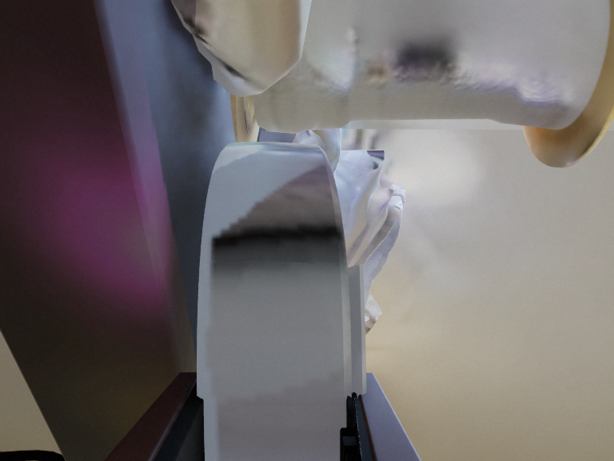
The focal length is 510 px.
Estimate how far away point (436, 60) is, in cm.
22.2
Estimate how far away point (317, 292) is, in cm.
9.5
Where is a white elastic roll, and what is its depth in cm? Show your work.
Pixel: (297, 341)
Edge pixels: (197, 301), (364, 301)
Span in the image = 364 - 197 = 167 px
Physical span ~ 3.1 cm
Depth = focal length * physical span / span in the image = 510 * 3.1 / 167 = 9.5 cm
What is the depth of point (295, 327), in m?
0.093
